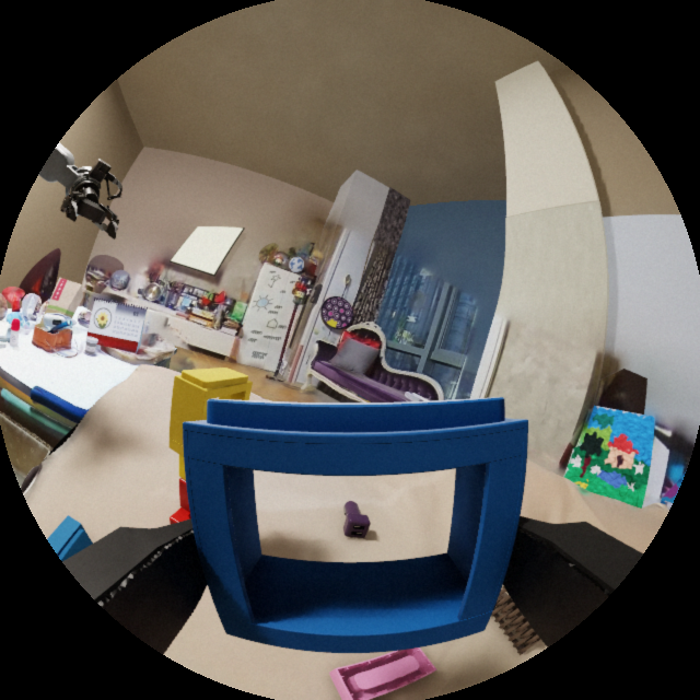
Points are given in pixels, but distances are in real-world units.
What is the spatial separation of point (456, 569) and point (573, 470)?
0.68 meters

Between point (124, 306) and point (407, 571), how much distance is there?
111.0cm

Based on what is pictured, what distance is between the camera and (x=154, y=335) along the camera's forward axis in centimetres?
100.3

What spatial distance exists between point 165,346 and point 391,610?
1352 millimetres

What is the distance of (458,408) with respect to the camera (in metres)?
0.04

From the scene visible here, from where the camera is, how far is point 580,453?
39.7 centimetres

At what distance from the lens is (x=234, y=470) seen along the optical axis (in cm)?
5.2

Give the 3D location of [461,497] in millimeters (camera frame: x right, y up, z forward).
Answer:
(32, -42, 57)

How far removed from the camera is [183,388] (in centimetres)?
13.8

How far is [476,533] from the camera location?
0.04 meters

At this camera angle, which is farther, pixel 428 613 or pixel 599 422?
pixel 599 422

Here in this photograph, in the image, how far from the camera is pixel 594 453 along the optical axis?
1.177 ft

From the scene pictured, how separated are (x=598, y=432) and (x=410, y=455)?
0.75m

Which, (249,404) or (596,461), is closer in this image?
(249,404)

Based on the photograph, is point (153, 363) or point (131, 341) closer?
point (131, 341)

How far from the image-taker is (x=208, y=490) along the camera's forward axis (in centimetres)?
3.4

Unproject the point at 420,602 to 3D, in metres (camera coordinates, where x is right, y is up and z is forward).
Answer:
(0.017, -0.062, 0.036)
